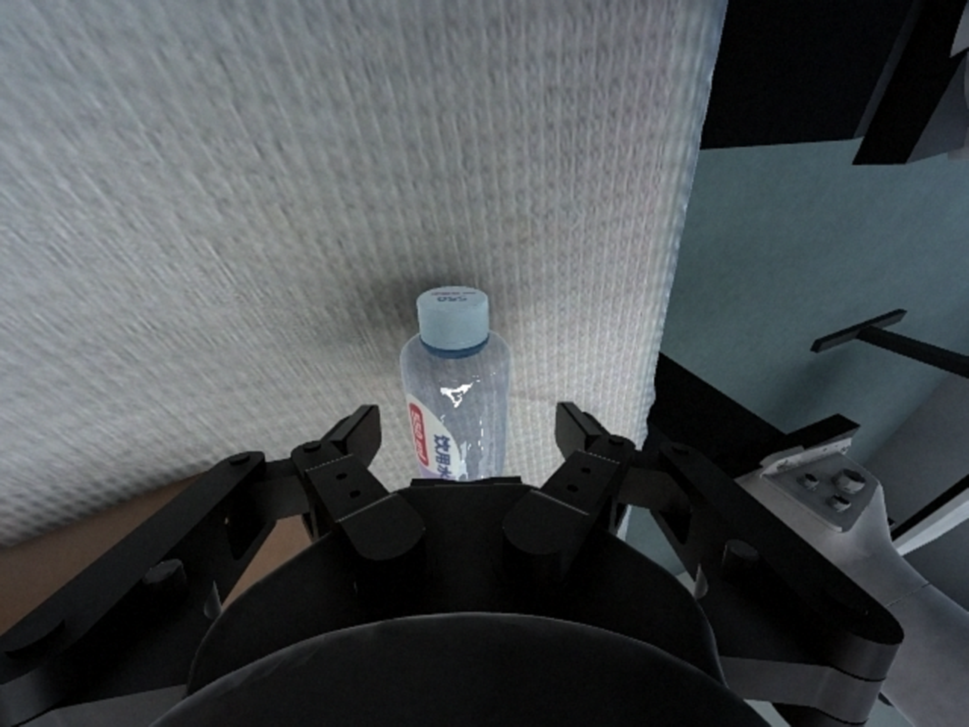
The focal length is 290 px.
[INFO] point (x=180, y=370) left or right of hand: left
[INFO] gripper line to point (x=221, y=321), vertical (wrist cam): 5 centimetres up
[INFO] L/R of point (x=99, y=420) w.r.t. gripper: left
